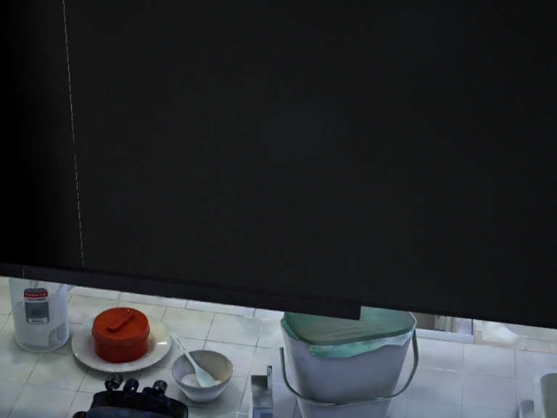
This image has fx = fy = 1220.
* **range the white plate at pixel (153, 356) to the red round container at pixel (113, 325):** 0.1 m
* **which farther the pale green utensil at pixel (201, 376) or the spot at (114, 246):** the pale green utensil at pixel (201, 376)
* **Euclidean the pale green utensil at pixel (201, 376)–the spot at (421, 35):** 1.1 m
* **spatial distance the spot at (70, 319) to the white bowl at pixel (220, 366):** 0.4 m
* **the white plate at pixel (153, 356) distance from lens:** 2.6 m
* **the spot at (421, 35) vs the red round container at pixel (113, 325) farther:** the red round container at pixel (113, 325)
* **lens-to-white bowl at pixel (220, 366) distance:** 2.5 m
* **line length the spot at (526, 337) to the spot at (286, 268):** 1.0 m
